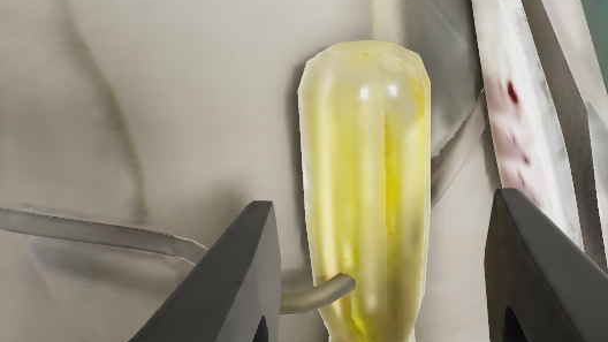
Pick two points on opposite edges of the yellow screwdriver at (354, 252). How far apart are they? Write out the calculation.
Physical span ~ 1.9 cm
Endpoints: (310, 252), (427, 252)
Apparent span = 427 - 310 = 117 px
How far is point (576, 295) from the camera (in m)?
0.062
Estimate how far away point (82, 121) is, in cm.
10.5
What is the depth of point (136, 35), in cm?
10.4
